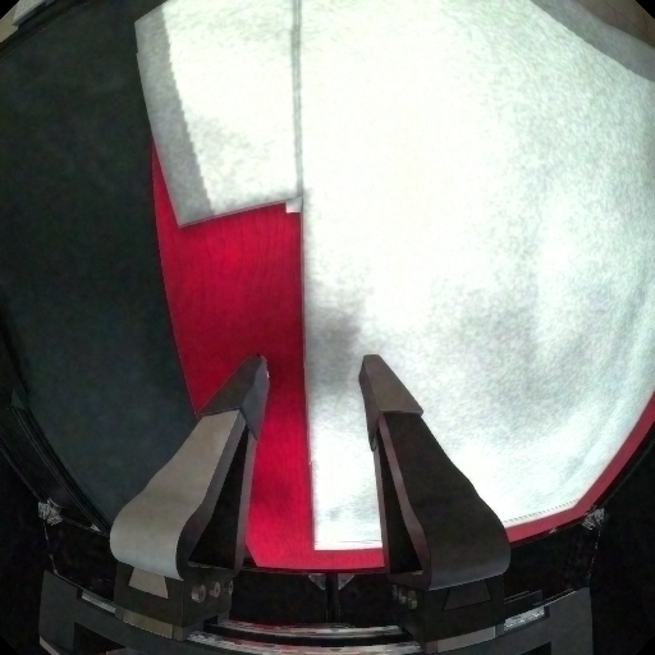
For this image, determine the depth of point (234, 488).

roughly 8.8 centimeters

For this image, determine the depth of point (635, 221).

roughly 9.9 centimeters

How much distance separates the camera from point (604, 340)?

roughly 13.0 centimeters

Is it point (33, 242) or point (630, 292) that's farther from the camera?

point (33, 242)

